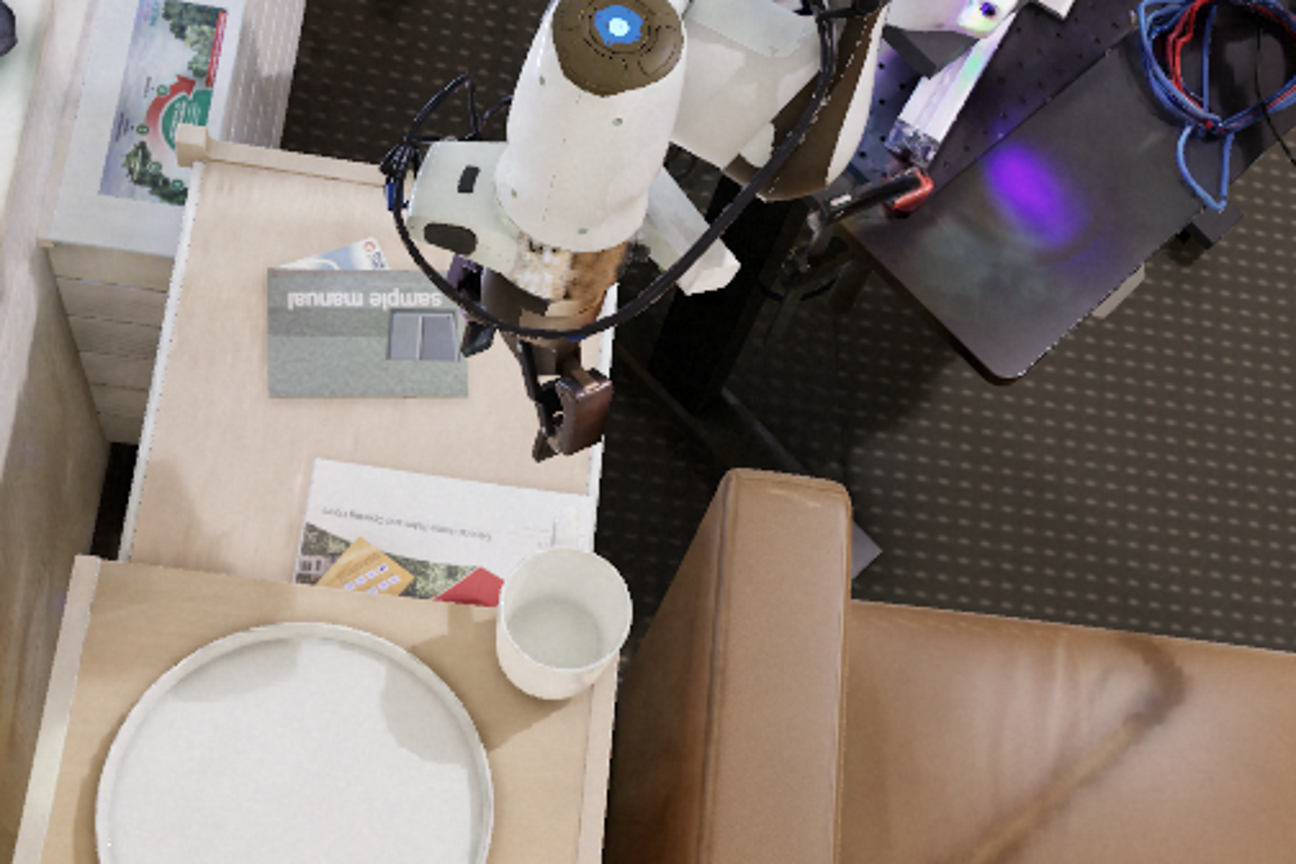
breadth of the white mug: 0.3 feet
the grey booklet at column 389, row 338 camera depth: 4.8 feet
